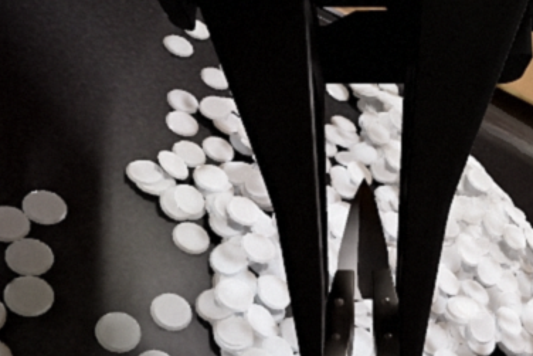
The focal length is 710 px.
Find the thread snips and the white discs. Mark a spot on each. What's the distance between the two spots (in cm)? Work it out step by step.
Thread snips: pixel (352, 273), depth ≈ 14.9 cm
White discs: pixel (481, 248), depth ≈ 35.8 cm
Difference across the image ≈ 6.5 cm
Depth difference = 35.8 − 14.9 = 20.9 cm
Total distance = √(difference across the image² + depth difference²) = √(6.5² + 20.9²) = 21.9 cm
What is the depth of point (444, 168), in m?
0.126
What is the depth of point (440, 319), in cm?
32.9
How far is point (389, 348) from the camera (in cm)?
13.3
